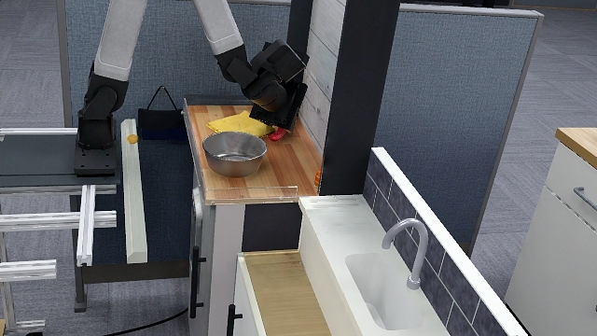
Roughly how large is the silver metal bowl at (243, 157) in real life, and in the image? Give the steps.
Actual span ≈ 10.7 cm
Edge pixels: (205, 154), (263, 154)
Span in the image = 263 - 205 = 58 px
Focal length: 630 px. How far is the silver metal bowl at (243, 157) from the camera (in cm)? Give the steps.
Distance = focal length * actual span / span in the image = 630 * 10.7 / 58 = 116.2 cm
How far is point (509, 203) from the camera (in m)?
2.417
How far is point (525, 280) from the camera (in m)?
1.690
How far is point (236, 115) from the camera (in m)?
1.375
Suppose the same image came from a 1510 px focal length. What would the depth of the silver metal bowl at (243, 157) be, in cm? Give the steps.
Distance = focal length * actual span / span in the image = 1510 * 10.7 / 58 = 278.6 cm
